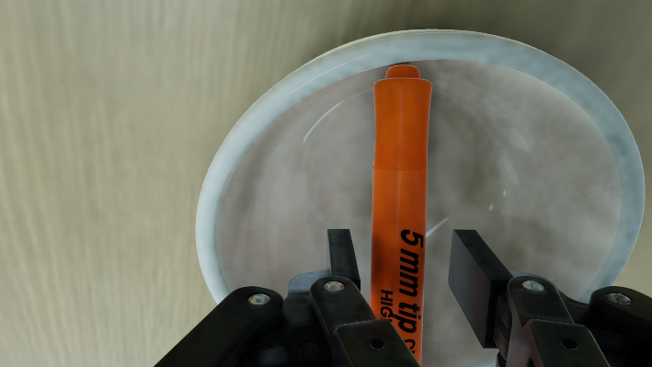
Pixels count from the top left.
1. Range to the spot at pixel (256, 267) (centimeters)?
It's roughly 17.8 centimeters from the lens.
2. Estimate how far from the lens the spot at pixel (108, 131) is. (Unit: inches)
The spot at pixel (108, 131) sits about 7.6 inches away.
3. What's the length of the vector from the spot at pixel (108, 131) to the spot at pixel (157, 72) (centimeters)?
approx 3.4 centimeters
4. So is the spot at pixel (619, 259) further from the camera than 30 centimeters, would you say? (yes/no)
no
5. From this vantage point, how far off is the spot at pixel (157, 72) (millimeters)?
181 millimeters.
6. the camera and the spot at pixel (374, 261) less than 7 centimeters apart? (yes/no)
no
